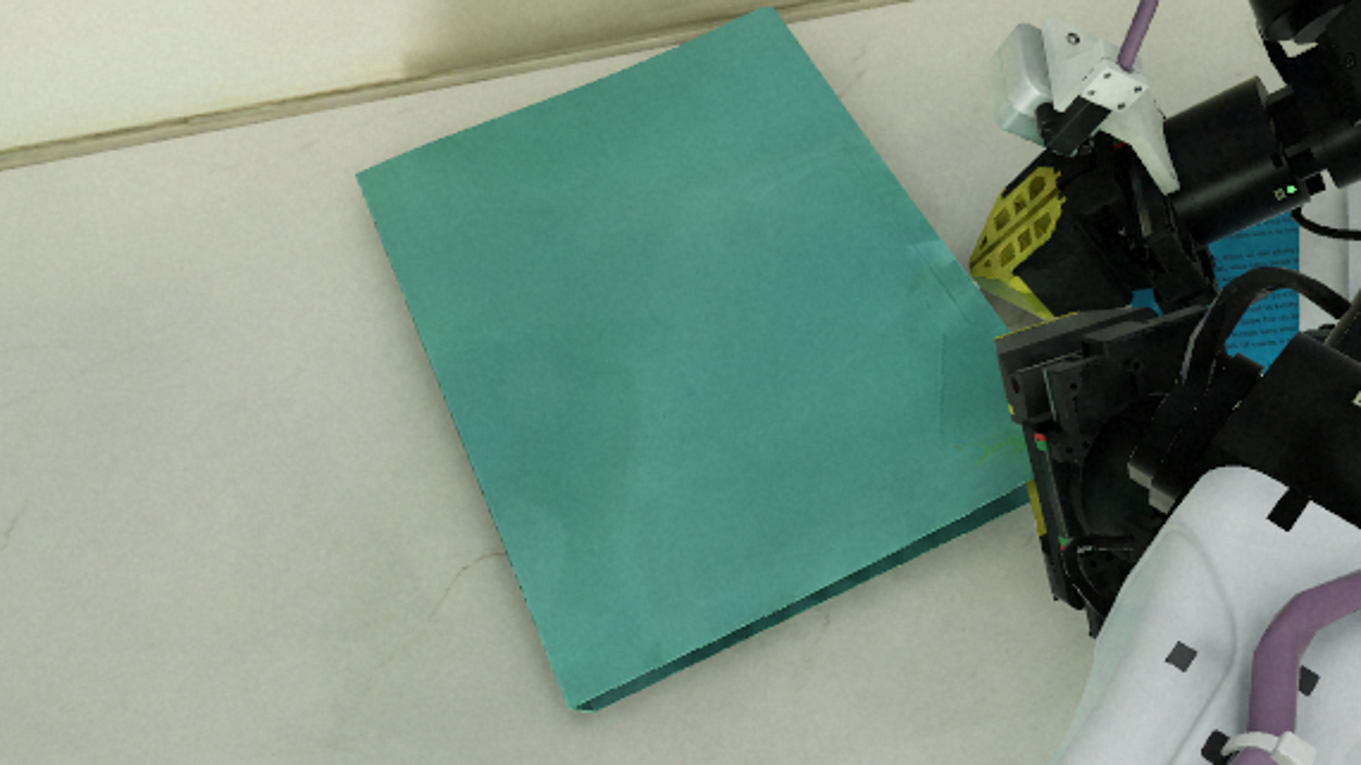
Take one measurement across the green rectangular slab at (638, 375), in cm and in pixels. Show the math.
Physical size ≈ 23.7 cm
Edge pixels: (462, 447), (948, 250)
Size in the image = √((948 - 462)² + (447 - 250)²) = 524 px
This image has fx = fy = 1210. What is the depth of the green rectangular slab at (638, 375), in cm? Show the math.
Depth = focal length · physical size / size in the image = 1210 · 23.7 / 524 = 54.7 cm
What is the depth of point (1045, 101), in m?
0.472
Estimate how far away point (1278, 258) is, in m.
0.592
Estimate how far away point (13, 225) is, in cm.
64.5
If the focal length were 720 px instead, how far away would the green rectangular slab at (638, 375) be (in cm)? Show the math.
Depth = focal length · physical size / size in the image = 720 · 23.7 / 524 = 32.6 cm
